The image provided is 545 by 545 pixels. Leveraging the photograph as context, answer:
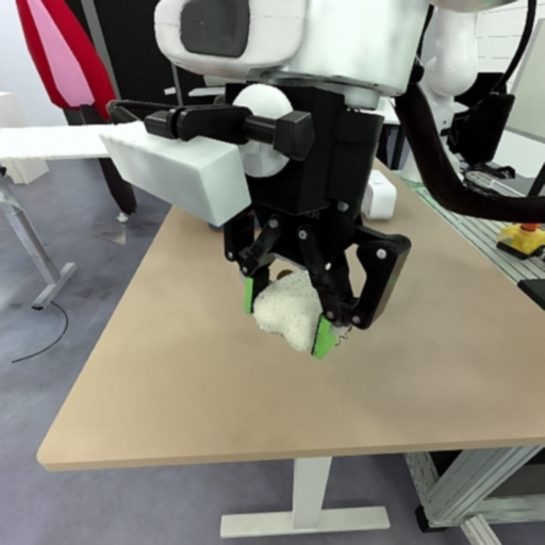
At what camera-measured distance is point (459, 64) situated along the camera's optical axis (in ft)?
2.814

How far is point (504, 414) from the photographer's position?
0.972 ft

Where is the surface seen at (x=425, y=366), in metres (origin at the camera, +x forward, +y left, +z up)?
(0.343, -0.175, -0.108)

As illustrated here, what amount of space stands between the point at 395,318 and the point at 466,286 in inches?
5.63

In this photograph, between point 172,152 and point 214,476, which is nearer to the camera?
point 172,152

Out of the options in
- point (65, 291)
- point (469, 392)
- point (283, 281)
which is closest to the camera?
point (283, 281)

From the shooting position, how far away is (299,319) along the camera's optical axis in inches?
9.01

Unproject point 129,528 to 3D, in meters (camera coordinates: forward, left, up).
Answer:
(0.926, 0.444, -0.794)

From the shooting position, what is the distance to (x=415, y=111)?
0.613 feet

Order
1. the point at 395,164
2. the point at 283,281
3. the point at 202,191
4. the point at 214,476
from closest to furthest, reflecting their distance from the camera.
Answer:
the point at 202,191 → the point at 283,281 → the point at 214,476 → the point at 395,164

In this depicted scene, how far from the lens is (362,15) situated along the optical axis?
12.3cm

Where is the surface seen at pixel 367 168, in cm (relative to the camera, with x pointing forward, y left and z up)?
(17.2, -5.5, 6.0)

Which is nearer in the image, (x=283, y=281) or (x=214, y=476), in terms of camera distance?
(x=283, y=281)

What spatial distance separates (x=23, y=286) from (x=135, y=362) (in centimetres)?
209.3

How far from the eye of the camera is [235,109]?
0.390ft

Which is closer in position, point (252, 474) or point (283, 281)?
point (283, 281)

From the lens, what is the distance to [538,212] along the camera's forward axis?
0.172 metres

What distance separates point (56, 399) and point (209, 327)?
129.8 centimetres

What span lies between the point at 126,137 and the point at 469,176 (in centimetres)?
145.2

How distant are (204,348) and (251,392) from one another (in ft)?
0.283

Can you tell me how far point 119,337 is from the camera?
0.391 m

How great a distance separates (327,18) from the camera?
0.406ft

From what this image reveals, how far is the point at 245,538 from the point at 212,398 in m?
0.887
